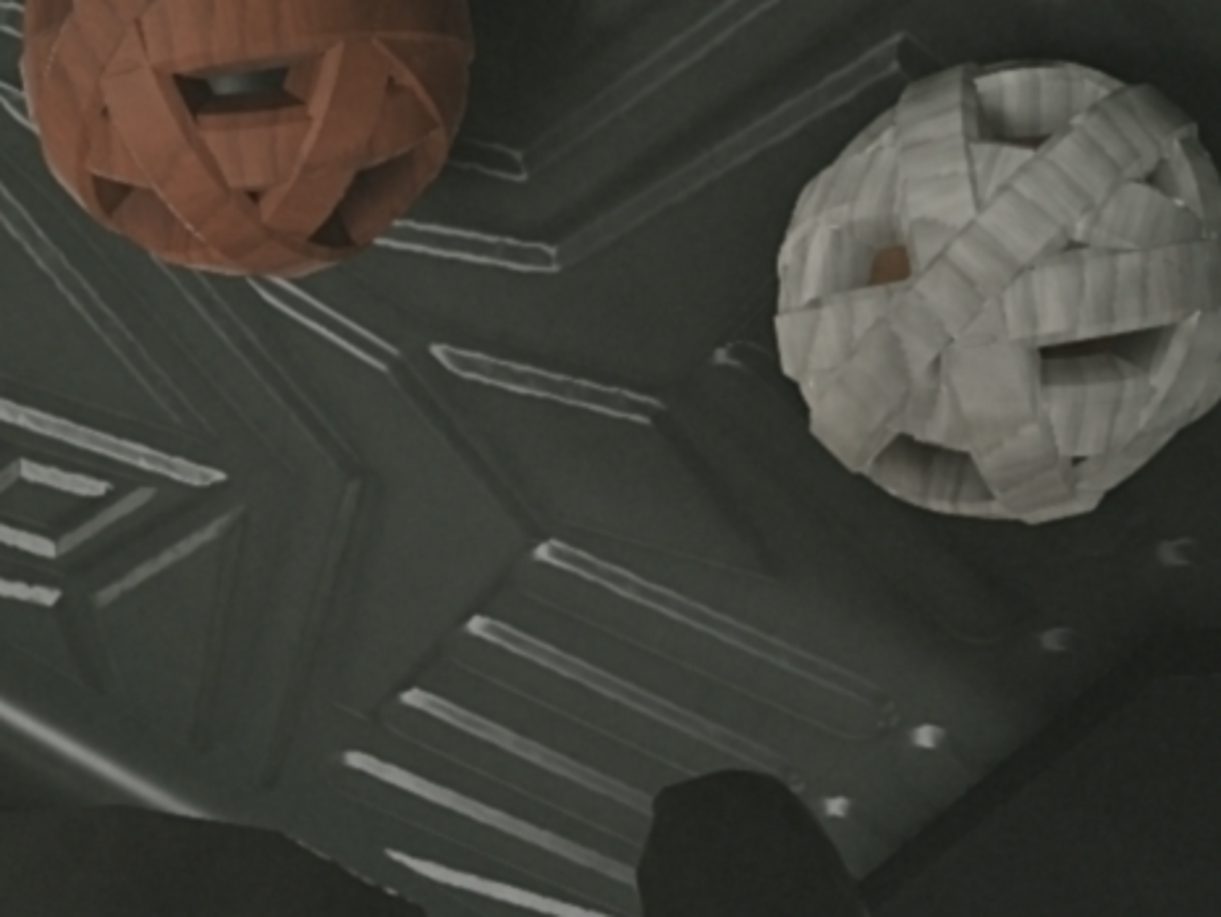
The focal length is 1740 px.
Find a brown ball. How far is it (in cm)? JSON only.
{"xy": [307, 27], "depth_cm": 14.3}
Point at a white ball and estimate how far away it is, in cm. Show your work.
Location: (1107, 237)
Opposite edges: (839, 461), (1191, 117)
Apparent size = √((1191 - 839)² + (461 - 117)²) = 492 px
True size ≈ 4.1 cm
Depth = focal length × true size / apparent size = 1740 × 4.1 / 492 = 14.5 cm
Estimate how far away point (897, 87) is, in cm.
17.2
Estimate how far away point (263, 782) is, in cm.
26.7
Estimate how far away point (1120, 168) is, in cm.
14.0
